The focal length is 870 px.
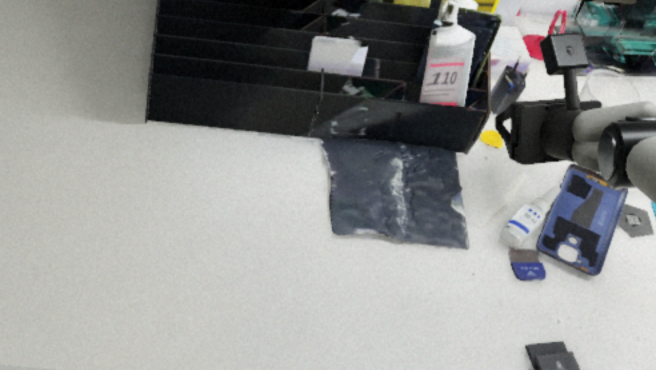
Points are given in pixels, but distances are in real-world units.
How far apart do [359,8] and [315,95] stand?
0.430ft

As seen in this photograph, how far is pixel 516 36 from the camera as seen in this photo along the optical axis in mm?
1245

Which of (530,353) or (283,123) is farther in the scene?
(283,123)

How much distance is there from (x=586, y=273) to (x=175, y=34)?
0.556 metres

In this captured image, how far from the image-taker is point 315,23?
42.17 inches

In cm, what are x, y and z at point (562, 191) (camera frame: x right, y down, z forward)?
(28.7, 0.8, 111.2)

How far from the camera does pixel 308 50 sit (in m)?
1.074

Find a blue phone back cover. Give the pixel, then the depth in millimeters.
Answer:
[591,213], 1097 millimeters

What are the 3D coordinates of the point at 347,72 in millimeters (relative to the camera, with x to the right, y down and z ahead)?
(22, -135, 1053)

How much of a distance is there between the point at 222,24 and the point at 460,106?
0.304m

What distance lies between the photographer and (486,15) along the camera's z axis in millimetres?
1015

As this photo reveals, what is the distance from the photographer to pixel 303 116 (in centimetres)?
106.7

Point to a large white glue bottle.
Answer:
[442, 48]

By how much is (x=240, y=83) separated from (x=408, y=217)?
251 millimetres

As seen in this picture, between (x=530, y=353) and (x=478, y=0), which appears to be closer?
(x=530, y=353)

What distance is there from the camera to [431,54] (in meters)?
1.017

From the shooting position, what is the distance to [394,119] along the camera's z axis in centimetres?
107.4

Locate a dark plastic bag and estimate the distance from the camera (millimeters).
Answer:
[372, 194], 1039 millimeters

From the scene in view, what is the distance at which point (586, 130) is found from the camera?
93.7 cm
